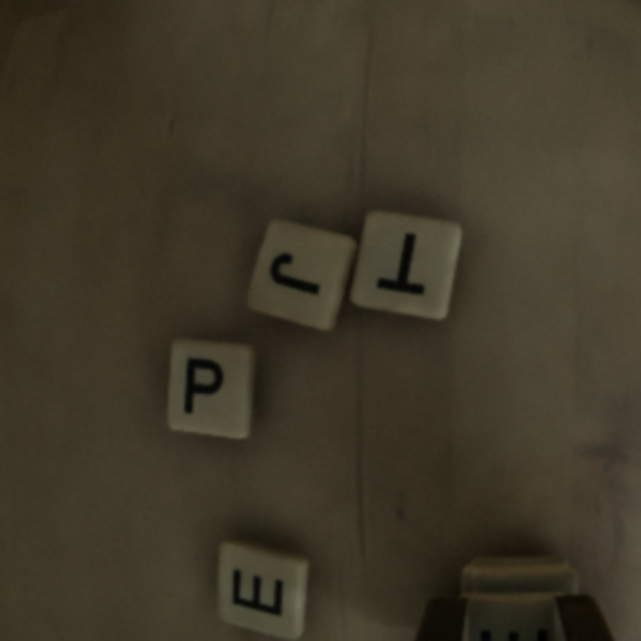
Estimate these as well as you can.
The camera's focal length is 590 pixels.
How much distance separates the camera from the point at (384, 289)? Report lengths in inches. Around 4 inches
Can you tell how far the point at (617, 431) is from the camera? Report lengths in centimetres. Around 10 centimetres
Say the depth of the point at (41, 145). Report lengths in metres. Around 0.15 metres
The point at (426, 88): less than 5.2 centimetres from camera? No
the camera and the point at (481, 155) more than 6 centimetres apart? Yes
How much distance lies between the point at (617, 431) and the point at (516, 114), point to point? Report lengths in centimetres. Around 7 centimetres
